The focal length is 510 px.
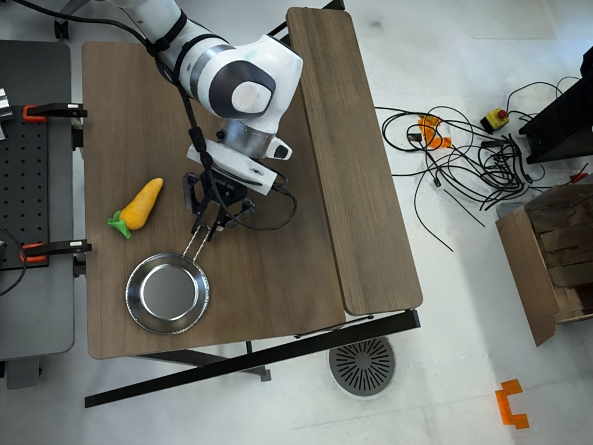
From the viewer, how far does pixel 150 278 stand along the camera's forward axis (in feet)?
2.763

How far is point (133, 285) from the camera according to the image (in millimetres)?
845

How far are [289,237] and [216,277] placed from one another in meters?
0.160

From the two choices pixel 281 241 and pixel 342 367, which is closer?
pixel 281 241

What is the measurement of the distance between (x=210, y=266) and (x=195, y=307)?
0.087 metres

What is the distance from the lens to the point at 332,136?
0.934 meters

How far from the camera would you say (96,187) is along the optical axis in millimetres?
918

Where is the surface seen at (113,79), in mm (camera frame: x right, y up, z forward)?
(-361, 281, 1007)

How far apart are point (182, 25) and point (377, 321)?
0.563 metres

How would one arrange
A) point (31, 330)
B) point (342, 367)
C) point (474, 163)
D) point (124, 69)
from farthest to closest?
point (474, 163)
point (342, 367)
point (124, 69)
point (31, 330)

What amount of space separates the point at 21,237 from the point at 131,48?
44.8 centimetres

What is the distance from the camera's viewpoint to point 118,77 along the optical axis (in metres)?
1.013

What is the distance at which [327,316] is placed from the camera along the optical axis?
0.939 m

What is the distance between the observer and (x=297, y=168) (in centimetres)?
104.1

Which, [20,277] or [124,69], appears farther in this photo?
[124,69]

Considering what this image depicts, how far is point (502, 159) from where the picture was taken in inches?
83.49

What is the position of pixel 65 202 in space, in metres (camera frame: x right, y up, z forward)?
(-0.402, 0.034, 0.890)
